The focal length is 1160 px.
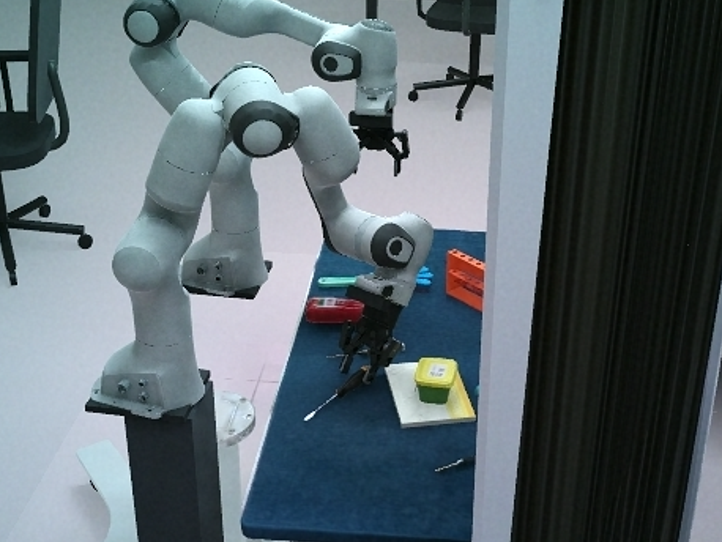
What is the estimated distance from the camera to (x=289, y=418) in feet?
7.385

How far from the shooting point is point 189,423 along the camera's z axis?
7.398ft

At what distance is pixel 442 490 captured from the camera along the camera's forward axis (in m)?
2.055

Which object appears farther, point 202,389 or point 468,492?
point 202,389

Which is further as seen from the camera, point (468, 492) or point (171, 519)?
point (171, 519)

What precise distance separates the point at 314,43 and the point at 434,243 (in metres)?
0.652

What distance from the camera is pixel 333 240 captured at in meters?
2.299

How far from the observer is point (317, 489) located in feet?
6.751

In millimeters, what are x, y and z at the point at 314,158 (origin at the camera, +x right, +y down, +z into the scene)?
(-83, -202, 2071)

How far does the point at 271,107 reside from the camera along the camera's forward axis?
6.413ft

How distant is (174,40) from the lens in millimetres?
2515

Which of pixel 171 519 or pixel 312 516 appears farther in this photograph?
pixel 171 519

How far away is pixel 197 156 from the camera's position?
2012 millimetres

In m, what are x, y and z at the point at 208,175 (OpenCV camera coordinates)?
(-0.270, -0.169, 2.054)

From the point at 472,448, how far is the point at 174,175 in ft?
2.445

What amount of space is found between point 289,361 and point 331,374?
0.337 ft

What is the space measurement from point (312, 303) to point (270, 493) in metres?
0.614
